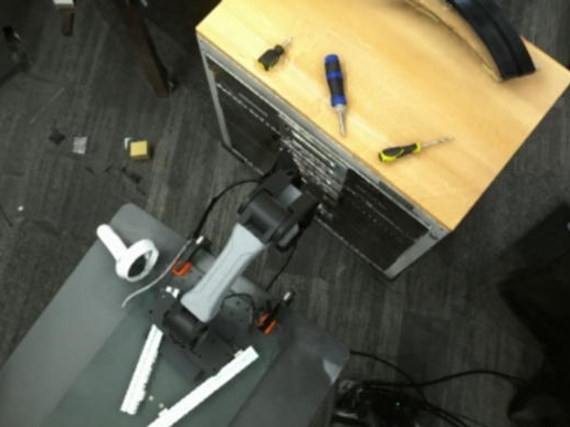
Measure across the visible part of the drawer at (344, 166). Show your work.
Real size: about 64.2 cm
Endpoints: (205, 57), (427, 231)
Size in the image = sqrt((427 - 205)^2 + (231 - 57)^2) = 282 px
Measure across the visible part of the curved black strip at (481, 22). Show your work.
Real size: about 10.5 cm
Endpoints: (465, 42), (497, 5)
Size in the image = sqrt((497 - 465)^2 + (42 - 5)^2) = 49 px
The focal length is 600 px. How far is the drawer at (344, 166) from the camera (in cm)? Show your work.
Depth = focal length * real size / size in the image = 600 * 64.2 / 282 = 136.6 cm
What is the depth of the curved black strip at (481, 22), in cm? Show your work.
Depth = focal length * real size / size in the image = 600 * 10.5 / 49 = 128.6 cm
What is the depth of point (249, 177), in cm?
216.6
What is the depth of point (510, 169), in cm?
218.6
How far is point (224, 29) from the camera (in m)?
1.325
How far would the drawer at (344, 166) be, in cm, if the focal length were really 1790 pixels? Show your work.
Depth = focal length * real size / size in the image = 1790 * 64.2 / 282 = 407.5 cm
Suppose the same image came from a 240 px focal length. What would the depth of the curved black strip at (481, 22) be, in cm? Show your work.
Depth = focal length * real size / size in the image = 240 * 10.5 / 49 = 51.4 cm
